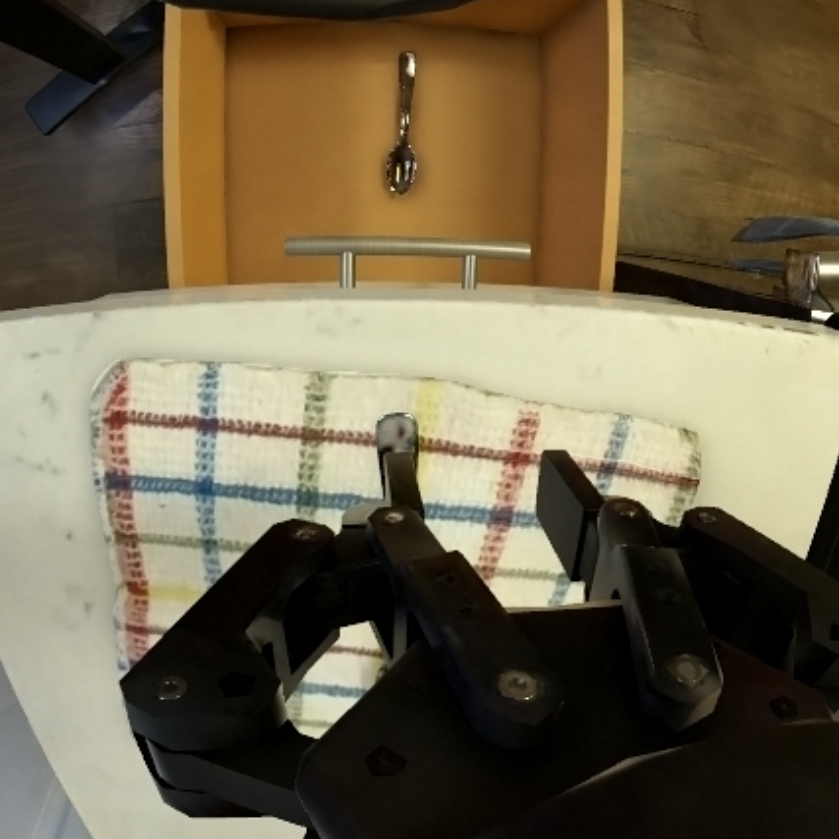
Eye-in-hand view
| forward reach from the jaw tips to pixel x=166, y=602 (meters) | 0.073 |
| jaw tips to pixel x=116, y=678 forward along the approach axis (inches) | 3.0 |
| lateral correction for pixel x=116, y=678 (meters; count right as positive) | -0.173 |
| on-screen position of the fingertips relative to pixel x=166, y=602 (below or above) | above |
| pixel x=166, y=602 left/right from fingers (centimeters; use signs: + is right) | -13.0 |
